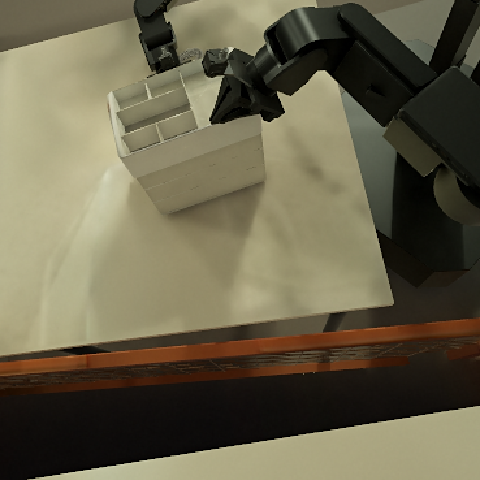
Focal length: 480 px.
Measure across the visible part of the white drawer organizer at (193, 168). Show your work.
Actual span ≈ 27.1 cm
Edges: (167, 70), (211, 198)
Span in pixels = √((211 − 167)² + (198 − 70)²) = 135 px
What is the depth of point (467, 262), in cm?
130.0
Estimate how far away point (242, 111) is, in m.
0.727
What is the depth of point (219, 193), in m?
0.985
